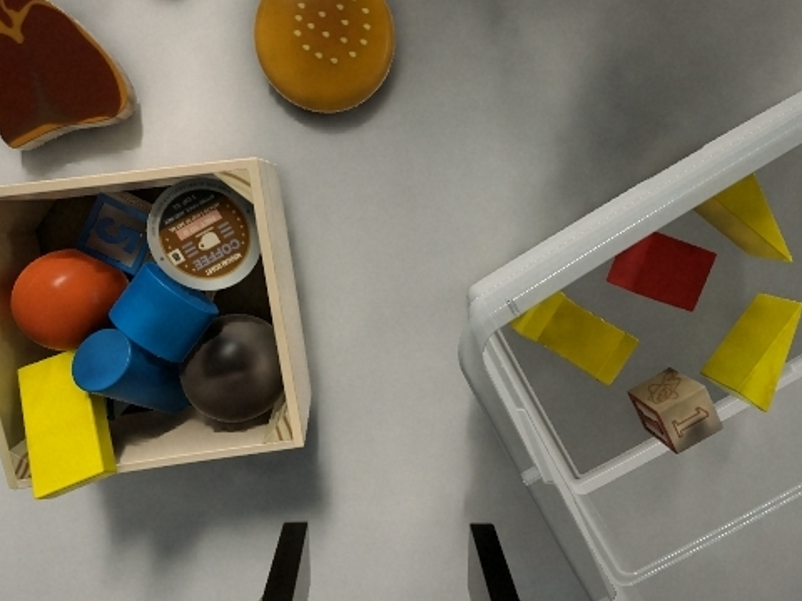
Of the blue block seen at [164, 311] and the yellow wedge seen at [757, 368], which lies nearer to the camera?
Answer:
the blue block
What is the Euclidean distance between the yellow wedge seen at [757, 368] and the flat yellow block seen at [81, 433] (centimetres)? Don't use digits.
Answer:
thirty-four centimetres
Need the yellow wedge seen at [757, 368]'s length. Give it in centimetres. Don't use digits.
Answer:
six centimetres
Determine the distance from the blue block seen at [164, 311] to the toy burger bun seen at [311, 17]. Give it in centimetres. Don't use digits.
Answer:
fifteen centimetres
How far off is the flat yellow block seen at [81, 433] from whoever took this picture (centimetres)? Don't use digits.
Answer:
twenty-one centimetres
